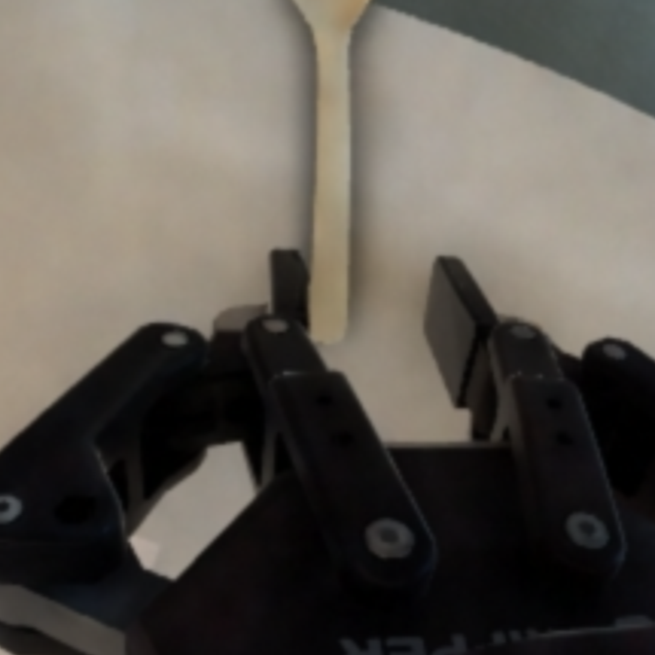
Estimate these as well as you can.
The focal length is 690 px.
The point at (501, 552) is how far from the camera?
Around 0.085m
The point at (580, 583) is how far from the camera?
Around 0.077m
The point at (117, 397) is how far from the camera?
Around 0.102m
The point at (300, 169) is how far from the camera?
Around 0.208m
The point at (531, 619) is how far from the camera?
Around 0.075m
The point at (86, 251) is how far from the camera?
Around 0.197m
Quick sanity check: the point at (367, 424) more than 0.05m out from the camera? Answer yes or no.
Yes
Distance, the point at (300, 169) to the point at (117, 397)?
Around 0.124m
